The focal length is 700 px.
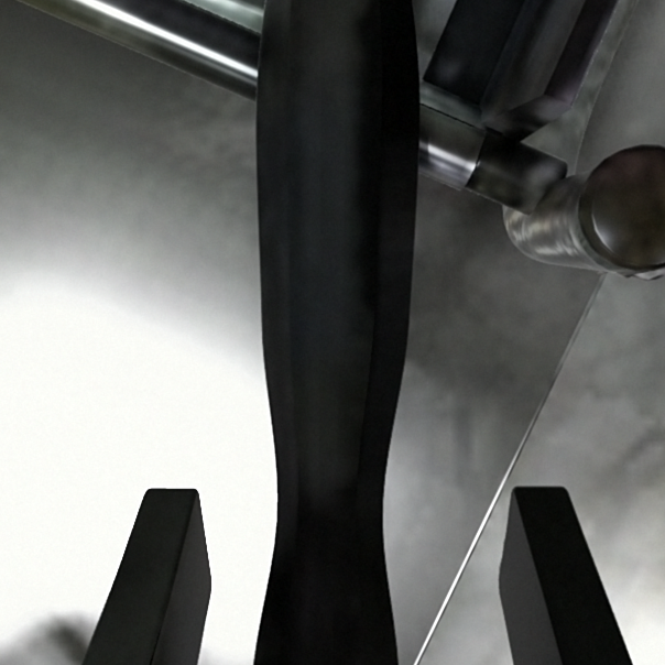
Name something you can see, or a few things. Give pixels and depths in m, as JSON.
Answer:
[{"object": "black spoon", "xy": [341, 341], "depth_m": 0.098}]

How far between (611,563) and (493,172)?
0.309 metres

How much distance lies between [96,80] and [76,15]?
71 mm

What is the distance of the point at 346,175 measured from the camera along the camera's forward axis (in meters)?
0.098

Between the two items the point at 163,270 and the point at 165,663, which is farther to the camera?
the point at 163,270

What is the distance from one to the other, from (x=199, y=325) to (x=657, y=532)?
0.933 feet

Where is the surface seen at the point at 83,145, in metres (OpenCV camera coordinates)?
(-0.064, -0.048, 0.179)

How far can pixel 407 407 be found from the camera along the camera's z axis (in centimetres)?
18.3

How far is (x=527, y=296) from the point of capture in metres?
0.180

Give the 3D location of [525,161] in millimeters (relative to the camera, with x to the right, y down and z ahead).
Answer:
(31, -27, 108)

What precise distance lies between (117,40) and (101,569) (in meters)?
0.136

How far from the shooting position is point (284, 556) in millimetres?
98

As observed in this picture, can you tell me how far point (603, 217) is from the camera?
0.280 ft

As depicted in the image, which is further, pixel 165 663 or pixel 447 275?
pixel 447 275

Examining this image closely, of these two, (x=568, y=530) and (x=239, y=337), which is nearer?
(x=568, y=530)

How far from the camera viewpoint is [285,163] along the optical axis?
100 mm

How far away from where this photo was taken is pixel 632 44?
0.570 feet

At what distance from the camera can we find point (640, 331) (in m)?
0.344
